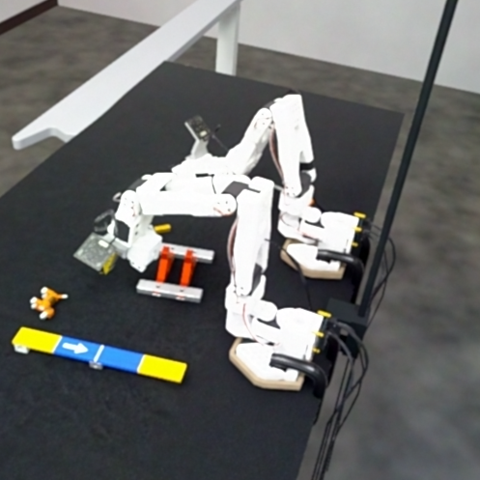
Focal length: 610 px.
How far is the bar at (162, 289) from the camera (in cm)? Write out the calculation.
Actual span ≈ 9.7 cm
Endpoints: (138, 285), (201, 296)
Span in the image = √((201 - 138)² + (296 - 285)²) = 64 px
Distance = focal length · actual span / span in the image = 610 · 9.7 / 64 = 92.5 cm
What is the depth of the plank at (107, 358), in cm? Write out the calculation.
Actual span ≈ 23.0 cm
Endpoints: (15, 337), (182, 376)
Span in the image = √((182 - 15)² + (376 - 337)²) = 171 px
Distance = focal length · actual span / span in the image = 610 · 23.0 / 171 = 82.0 cm
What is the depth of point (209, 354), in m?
0.84
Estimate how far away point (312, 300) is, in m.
0.94
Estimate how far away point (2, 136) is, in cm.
266.6
